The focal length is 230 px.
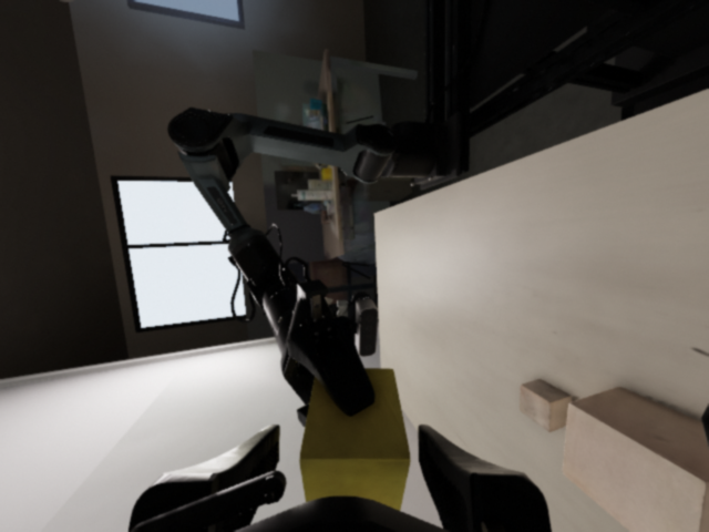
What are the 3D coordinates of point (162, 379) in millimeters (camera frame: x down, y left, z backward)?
(525, 889, -1049)

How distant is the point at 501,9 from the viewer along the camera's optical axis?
0.349 metres

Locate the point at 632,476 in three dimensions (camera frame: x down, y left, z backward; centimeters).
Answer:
(17.0, -22.5, -18.4)

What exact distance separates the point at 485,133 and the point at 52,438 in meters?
2.198

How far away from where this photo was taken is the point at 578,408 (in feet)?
0.709

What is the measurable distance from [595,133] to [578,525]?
485 mm

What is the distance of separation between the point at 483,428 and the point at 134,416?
1.141 m

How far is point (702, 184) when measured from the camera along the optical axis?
0.187m

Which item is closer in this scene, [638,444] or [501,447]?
[638,444]

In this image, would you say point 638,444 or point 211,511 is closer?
point 211,511

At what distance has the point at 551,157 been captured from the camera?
0.956 feet

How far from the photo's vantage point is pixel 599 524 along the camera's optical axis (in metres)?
0.273

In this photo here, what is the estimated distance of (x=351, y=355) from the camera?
0.175 metres

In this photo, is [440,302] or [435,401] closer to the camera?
[440,302]

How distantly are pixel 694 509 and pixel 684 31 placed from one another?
75.4cm

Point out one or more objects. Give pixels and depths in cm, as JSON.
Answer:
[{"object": "smallest light wooden cube", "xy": [551, 402], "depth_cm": 28.0}]

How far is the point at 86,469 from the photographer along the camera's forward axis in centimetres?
62.9

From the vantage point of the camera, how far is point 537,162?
12.08 inches
